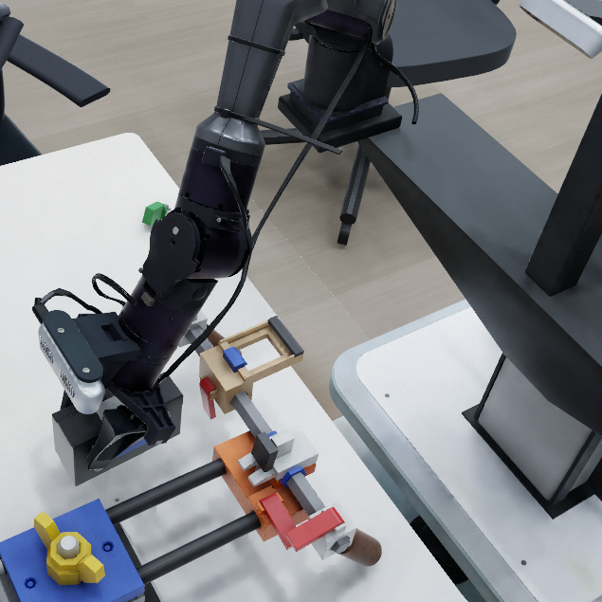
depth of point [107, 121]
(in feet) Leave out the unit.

8.2

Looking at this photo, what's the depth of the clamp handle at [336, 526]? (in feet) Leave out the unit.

2.6

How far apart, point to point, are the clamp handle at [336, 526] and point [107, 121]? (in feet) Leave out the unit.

6.2

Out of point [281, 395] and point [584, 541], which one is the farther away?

point [584, 541]

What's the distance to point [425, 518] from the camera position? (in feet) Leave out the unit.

4.3

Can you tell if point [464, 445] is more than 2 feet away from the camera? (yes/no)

yes

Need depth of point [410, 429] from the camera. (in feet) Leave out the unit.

4.5

